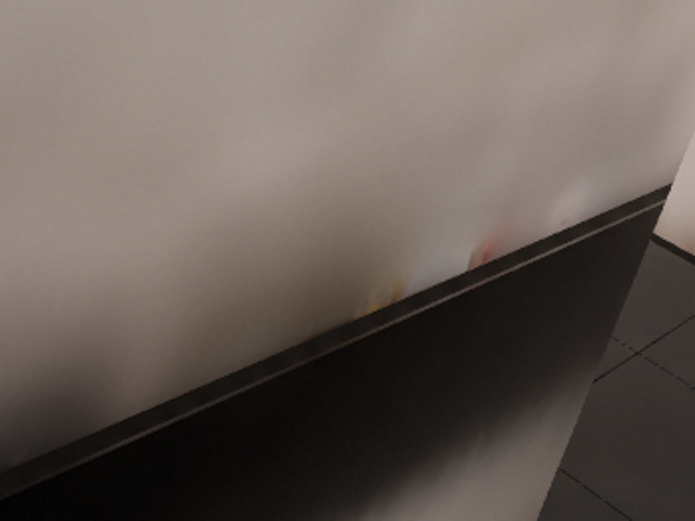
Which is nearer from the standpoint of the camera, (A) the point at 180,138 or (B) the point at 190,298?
(A) the point at 180,138

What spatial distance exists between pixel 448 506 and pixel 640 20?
66.7cm

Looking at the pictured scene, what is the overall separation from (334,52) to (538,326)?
64.4 centimetres

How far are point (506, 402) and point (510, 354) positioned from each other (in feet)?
0.313

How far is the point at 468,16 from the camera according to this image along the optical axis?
0.976 meters

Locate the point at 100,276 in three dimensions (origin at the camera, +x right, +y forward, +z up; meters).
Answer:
(-0.176, 0.816, -0.012)

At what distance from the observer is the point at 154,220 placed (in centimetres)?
82.6

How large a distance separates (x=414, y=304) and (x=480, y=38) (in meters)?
0.291

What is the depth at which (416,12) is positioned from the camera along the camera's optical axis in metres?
0.921

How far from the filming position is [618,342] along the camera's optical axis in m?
2.523

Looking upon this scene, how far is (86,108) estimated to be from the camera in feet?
2.375

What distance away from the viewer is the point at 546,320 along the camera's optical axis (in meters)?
1.432

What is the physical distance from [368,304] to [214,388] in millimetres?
188

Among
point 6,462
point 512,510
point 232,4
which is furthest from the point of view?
point 512,510

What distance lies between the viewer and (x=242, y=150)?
0.856 meters

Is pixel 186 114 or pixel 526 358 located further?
pixel 526 358

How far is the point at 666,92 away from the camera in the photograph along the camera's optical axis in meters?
1.333

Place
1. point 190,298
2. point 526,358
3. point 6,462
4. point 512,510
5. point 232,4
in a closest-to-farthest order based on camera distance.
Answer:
point 232,4, point 6,462, point 190,298, point 526,358, point 512,510

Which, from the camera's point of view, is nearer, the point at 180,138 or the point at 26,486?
the point at 180,138

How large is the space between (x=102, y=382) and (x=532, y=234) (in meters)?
0.569

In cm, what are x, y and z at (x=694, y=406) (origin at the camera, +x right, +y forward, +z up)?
(68.4, 238.9, -28.8)

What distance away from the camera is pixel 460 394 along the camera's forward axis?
53.80 inches

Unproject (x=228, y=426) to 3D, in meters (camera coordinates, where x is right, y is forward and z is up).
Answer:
(-0.107, 1.043, -0.149)
